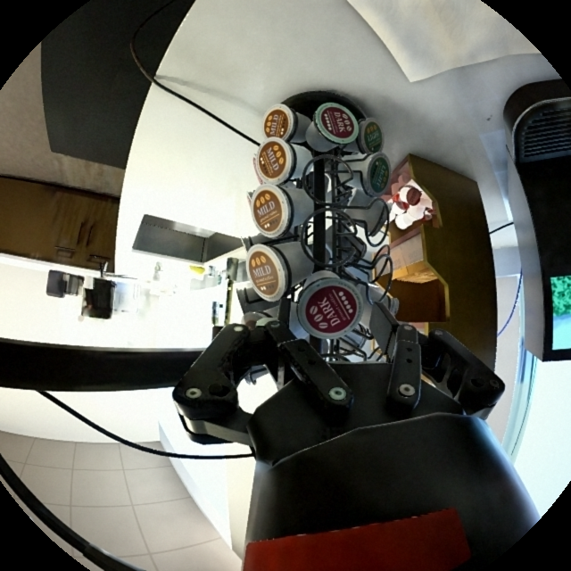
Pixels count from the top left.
camera depth of the black pod rack at (297, 103): 9.1 in
camera depth of point (211, 282): 54.8 in
camera depth of point (380, 93): 8.3 in
camera depth of point (136, 108): 37.0 in
